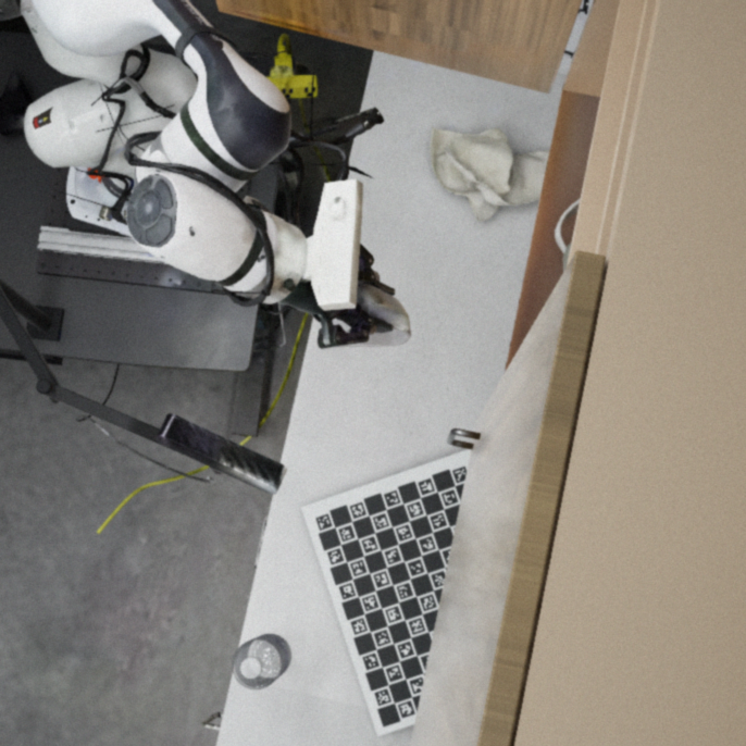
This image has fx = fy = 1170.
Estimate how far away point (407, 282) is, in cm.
201.5
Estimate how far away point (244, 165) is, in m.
1.160
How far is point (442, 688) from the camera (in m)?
1.084
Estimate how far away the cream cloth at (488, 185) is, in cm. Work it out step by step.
Actual size: about 15.3 cm
Edge pixels: (487, 219), (490, 128)
Apparent size = sqrt((490 - 487)^2 + (219 - 128)^2) = 91 px
Depth = focal length * actual size / apparent size = 1170 * 15.3 / 91 = 196.7 cm
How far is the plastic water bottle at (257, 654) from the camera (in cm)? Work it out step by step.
Actual size: about 7.0 cm
Edge pixels: (250, 639), (272, 682)
Apparent size = sqrt((272 - 250)^2 + (682 - 639)^2) = 48 px
Depth = focal length * actual size / apparent size = 1170 * 7.0 / 48 = 170.6 cm
